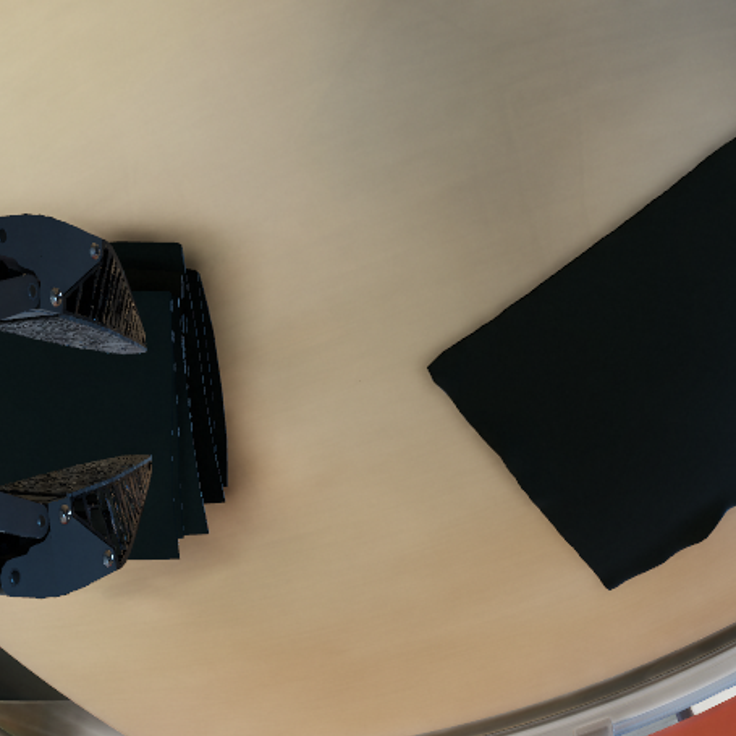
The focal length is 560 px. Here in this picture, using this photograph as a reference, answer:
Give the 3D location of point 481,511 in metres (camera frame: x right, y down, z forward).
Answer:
(0.081, 0.102, 0.388)

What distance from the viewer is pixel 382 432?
341mm

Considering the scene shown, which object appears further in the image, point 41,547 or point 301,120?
point 301,120

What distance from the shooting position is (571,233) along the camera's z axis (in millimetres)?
283

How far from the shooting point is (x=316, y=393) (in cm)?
32.2

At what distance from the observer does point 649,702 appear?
557 mm

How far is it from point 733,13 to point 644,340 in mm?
202

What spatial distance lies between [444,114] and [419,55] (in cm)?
3.0

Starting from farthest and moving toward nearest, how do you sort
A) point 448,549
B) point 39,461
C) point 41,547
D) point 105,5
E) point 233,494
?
point 448,549
point 233,494
point 39,461
point 105,5
point 41,547

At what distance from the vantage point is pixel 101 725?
29.54 inches

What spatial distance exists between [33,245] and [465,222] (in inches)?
8.36

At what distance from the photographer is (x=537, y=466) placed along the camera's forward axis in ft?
1.190

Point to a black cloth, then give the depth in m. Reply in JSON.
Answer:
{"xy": [728, 303], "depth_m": 0.310}

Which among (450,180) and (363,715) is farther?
(363,715)

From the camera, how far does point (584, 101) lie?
245 mm

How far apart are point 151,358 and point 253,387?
0.068 meters

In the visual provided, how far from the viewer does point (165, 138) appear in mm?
239

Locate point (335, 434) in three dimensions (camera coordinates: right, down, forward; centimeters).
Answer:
(-1.9, 4.0, 33.9)
